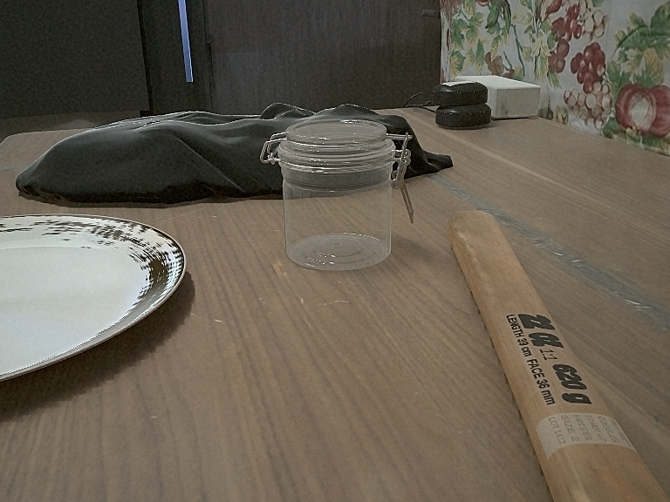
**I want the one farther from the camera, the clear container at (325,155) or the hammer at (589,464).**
clear container

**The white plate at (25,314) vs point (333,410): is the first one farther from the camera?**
yes

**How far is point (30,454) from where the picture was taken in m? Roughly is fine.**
0.28

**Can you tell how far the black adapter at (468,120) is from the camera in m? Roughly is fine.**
0.88

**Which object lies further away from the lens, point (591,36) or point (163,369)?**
point (591,36)

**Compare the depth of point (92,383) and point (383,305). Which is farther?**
point (383,305)

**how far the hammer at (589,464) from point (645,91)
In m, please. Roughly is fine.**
0.66

